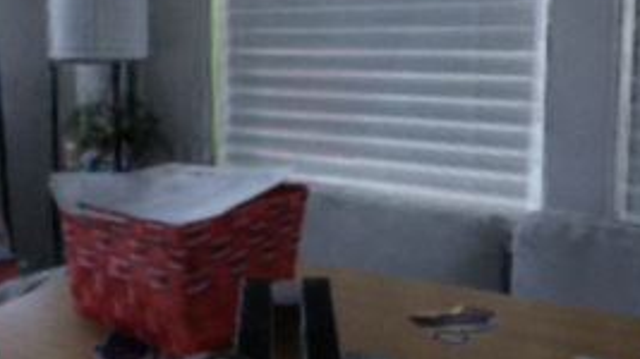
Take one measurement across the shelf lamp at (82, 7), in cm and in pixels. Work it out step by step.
Actual size ~ 29.4 cm
Edge pixels: (46, 7), (146, 7)
Size in the image = 146 - 46 = 100 px
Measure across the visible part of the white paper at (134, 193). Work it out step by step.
Actual size ~ 13.6 cm
Edge pixels: (52, 193), (261, 193)
Size in the image = 261 - 52 = 209 px
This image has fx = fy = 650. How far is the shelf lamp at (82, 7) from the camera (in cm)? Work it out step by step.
Depth = focal length * actual size / size in the image = 650 * 29.4 / 100 = 191.1 cm
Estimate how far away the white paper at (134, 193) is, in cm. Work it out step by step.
Depth = focal length * actual size / size in the image = 650 * 13.6 / 209 = 42.3 cm
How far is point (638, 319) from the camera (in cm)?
45.2
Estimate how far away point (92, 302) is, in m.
0.436
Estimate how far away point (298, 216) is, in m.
0.462
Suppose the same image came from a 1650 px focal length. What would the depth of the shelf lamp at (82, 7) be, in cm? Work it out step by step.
Depth = focal length * actual size / size in the image = 1650 * 29.4 / 100 = 485.1 cm
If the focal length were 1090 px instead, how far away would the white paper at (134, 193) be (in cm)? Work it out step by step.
Depth = focal length * actual size / size in the image = 1090 * 13.6 / 209 = 70.9 cm
